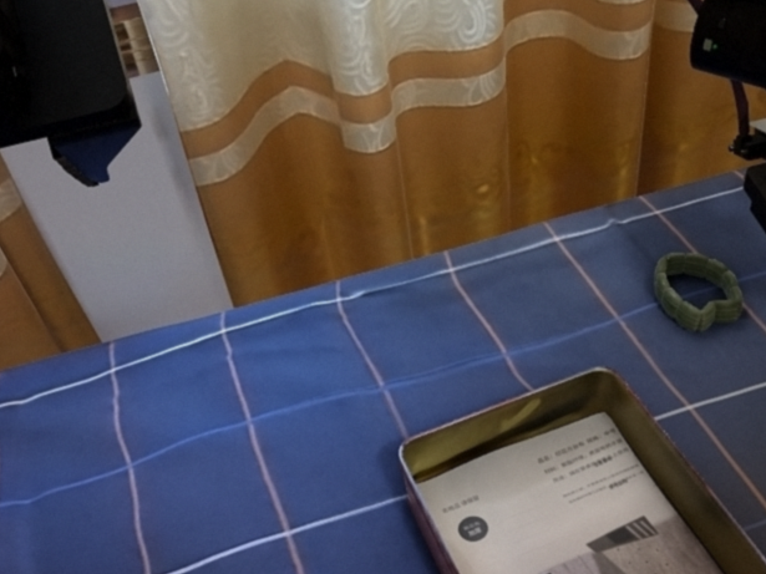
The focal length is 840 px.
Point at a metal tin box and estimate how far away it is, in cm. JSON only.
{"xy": [497, 421], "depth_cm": 54.4}
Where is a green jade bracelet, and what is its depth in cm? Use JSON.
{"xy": [705, 316], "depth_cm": 61.4}
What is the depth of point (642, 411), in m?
0.525
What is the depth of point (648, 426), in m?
0.524
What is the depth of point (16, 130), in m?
0.187
